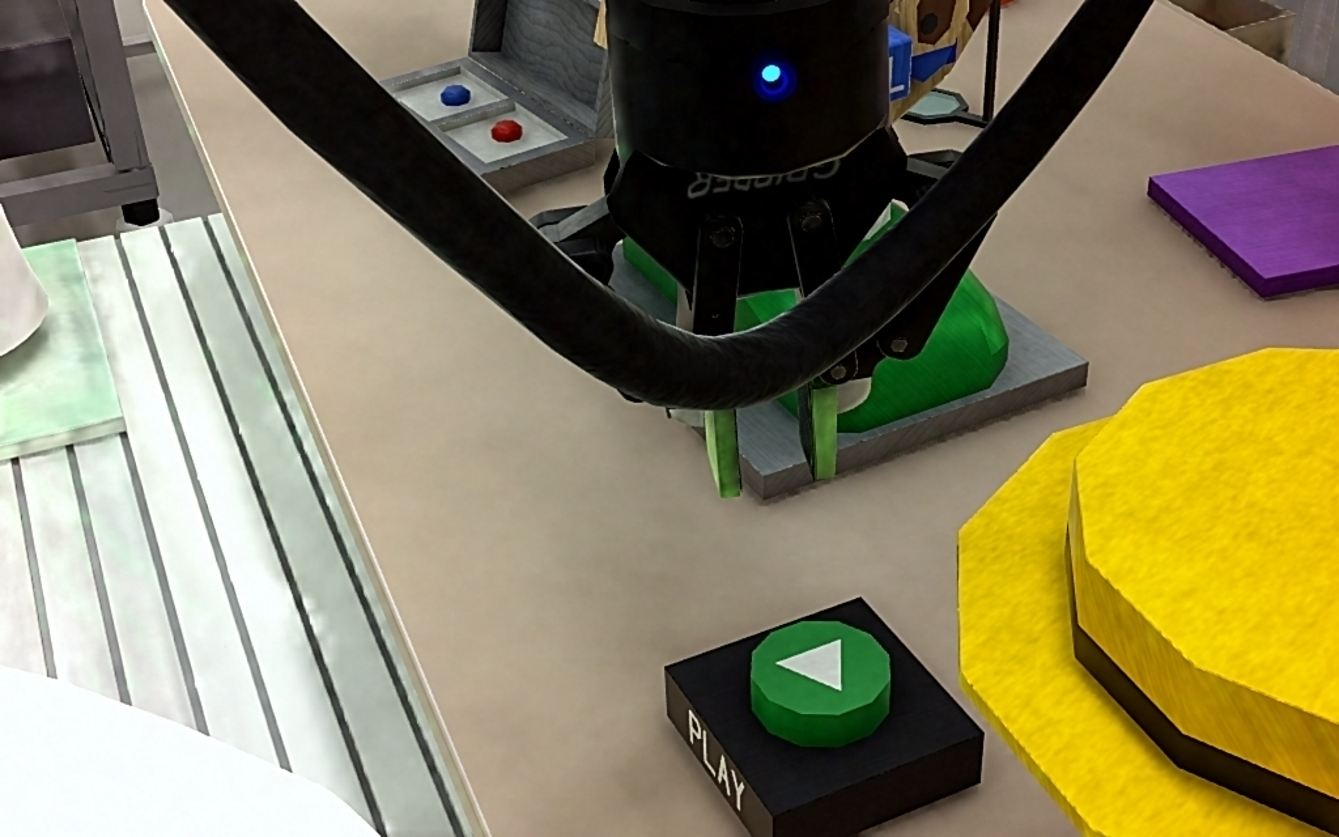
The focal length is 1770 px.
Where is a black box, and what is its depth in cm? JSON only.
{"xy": [840, 722], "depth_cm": 55.0}
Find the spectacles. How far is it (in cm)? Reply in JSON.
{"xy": [927, 111], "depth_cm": 99.0}
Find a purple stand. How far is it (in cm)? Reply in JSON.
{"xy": [1254, 216], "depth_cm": 85.6}
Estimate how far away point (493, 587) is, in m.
0.666
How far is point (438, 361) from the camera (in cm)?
80.0
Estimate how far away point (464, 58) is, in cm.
104.6
